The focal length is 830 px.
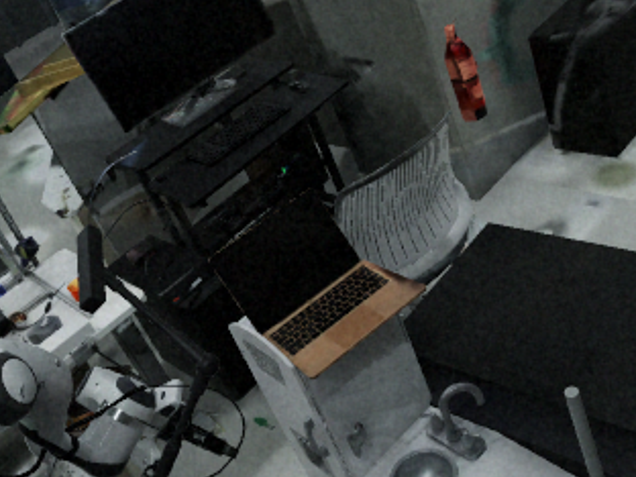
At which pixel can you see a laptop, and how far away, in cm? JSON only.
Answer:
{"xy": [294, 310], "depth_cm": 190.4}

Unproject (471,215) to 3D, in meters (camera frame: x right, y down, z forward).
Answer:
(0.474, -0.073, 2.549)

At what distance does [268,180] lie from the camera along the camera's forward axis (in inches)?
141.18

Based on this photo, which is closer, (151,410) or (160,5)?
(151,410)

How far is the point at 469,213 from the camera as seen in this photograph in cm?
254.8

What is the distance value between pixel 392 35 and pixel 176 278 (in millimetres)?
1243

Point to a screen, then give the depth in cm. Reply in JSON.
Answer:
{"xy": [137, 37], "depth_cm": 304.3}

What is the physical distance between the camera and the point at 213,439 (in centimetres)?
170.9

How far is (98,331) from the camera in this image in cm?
250.1

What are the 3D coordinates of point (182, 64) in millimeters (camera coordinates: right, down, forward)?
(-522, -672, 3190)

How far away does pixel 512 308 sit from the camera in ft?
6.859

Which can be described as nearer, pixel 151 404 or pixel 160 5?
pixel 151 404

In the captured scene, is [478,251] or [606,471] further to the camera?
[478,251]

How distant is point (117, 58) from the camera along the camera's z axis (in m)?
3.008

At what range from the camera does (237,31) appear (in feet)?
10.898

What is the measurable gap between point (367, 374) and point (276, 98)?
165.9cm

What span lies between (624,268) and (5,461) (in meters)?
2.386

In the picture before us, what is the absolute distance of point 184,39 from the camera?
3.172m

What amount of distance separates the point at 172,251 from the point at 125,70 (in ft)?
2.253
